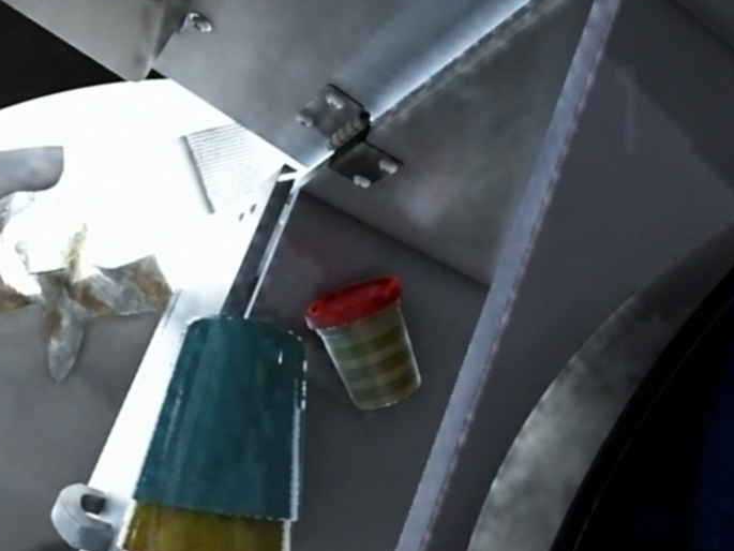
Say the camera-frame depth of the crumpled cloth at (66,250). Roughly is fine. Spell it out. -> Sixty-two centimetres
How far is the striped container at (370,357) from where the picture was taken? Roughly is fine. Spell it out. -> Thirty-five centimetres
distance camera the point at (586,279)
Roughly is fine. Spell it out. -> Fifteen centimetres
